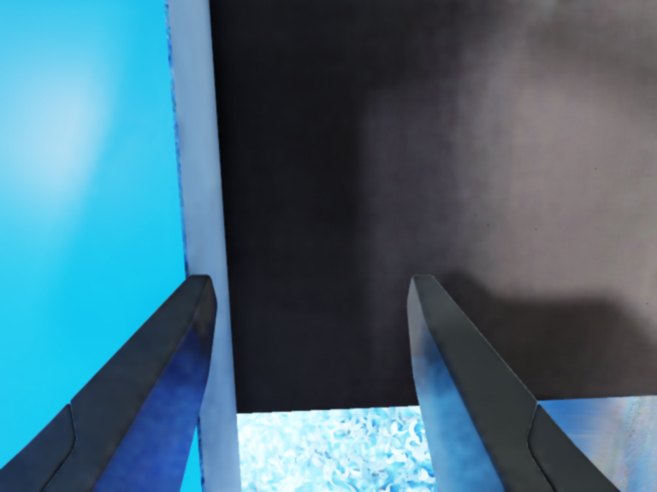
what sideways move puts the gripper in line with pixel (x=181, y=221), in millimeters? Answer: left 27 millimeters
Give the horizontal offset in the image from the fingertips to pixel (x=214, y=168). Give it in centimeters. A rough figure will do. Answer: left 3 centimeters
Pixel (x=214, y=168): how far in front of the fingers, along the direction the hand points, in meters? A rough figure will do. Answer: 0.04 meters
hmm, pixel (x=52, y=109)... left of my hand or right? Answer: left
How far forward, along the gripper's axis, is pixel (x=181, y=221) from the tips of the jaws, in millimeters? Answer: 6 millimeters
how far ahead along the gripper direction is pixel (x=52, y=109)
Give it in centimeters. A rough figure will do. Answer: 2 centimeters
